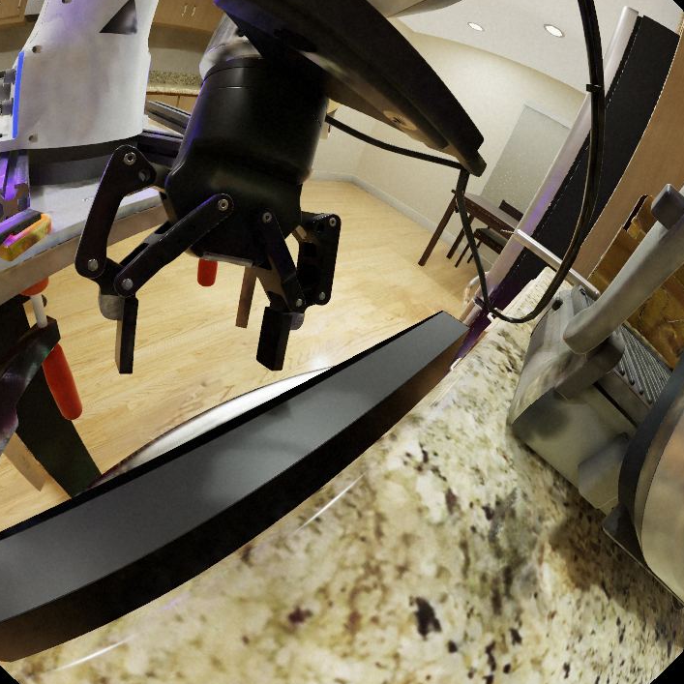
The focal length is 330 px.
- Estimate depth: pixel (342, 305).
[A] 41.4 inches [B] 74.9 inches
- B
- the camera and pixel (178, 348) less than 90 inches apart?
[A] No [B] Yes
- B
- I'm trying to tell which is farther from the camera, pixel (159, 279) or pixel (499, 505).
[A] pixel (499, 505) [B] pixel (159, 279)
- B
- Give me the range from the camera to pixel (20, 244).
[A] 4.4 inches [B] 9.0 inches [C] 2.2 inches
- A
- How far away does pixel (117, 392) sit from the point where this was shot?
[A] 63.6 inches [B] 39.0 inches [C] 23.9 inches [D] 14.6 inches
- B
